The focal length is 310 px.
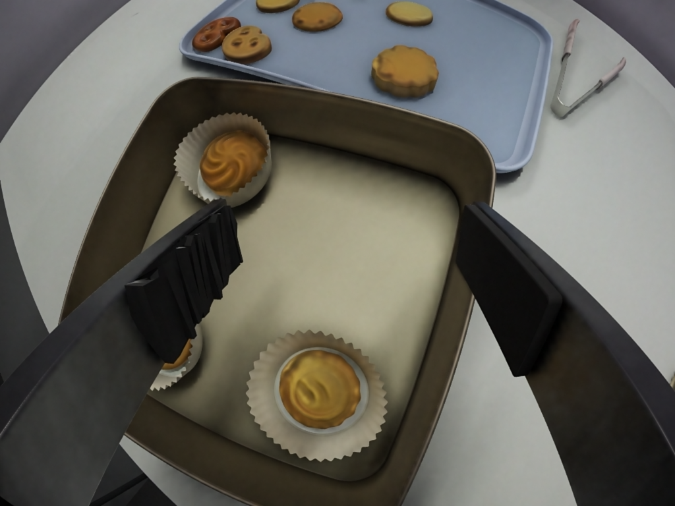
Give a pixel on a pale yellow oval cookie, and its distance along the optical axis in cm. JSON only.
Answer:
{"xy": [419, 18], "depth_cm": 20.1}

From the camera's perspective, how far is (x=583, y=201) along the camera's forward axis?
0.168 meters

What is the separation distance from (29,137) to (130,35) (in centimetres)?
18.0

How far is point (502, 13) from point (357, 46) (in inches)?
6.80

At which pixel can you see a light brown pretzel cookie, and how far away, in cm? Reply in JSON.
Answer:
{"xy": [242, 51], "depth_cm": 19.6}

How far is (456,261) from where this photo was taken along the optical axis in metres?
0.089

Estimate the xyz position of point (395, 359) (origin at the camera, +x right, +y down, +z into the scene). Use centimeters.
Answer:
(3.0, 5.5, 15.0)

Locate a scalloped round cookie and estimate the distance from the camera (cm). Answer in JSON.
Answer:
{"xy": [410, 80], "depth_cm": 17.4}

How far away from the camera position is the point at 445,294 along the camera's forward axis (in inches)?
5.96

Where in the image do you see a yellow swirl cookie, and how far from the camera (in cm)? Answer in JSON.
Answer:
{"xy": [328, 391], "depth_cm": 13.3}

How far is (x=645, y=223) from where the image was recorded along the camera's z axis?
161 mm

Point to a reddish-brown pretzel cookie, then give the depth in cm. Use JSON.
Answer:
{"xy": [226, 25], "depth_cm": 21.2}

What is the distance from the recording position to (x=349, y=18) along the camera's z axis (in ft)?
0.695

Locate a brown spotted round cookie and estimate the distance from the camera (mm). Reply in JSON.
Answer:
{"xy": [324, 18], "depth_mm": 203}

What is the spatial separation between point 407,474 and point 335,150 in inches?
6.86

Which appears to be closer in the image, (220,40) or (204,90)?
(204,90)

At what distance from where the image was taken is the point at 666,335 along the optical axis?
0.454ft

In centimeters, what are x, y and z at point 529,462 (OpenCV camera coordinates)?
(11.8, 12.9, 13.1)

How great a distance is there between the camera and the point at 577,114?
0.611 feet

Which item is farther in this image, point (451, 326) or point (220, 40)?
point (220, 40)

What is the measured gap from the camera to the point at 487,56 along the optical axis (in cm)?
19.6

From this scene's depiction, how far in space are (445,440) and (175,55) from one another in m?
0.372

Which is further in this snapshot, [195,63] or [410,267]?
[195,63]
